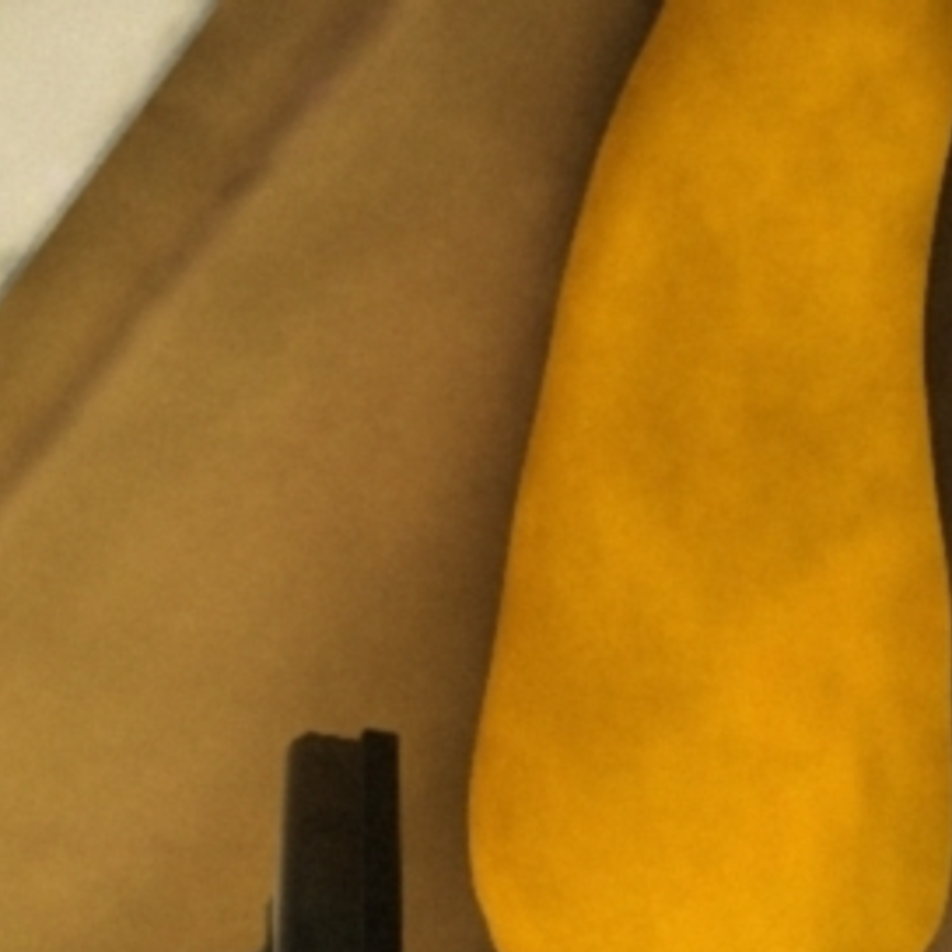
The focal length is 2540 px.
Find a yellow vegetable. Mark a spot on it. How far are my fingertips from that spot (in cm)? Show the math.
Where the fingertips would meet: pixel (789, 834), depth ≈ 17.2 cm
Yellow vegetable: pixel (782, 666), depth ≈ 19.6 cm
Ahead = object depth − fingertip depth = 19.6 − 17.2 = 2.4 cm
Right of the fingertips ≈ 0.4 cm
Down from the fingertips ≈ -1.3 cm
Distance = √(ahead² + right² + down²) = √(2.4² + 0.4² + (-1.3)²) = 2.8 cm
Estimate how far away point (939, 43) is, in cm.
17.8
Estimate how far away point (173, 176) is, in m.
0.200
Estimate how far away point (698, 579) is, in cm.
19.4
